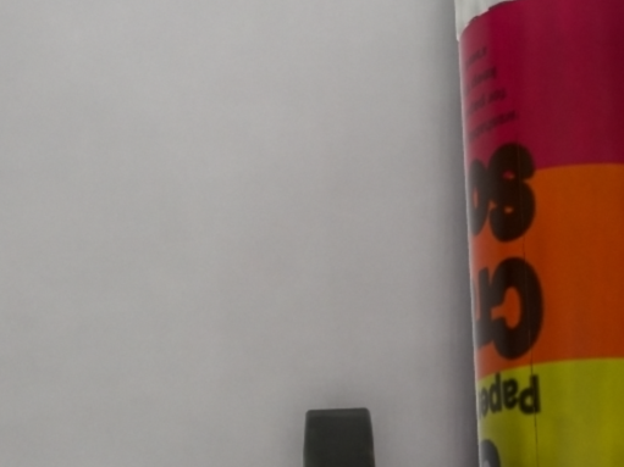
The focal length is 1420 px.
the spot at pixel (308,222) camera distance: 20.1 cm.
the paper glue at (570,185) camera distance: 17.2 cm.
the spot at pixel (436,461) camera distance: 19.1 cm.
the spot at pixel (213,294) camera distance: 19.8 cm.
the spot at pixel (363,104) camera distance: 20.6 cm.
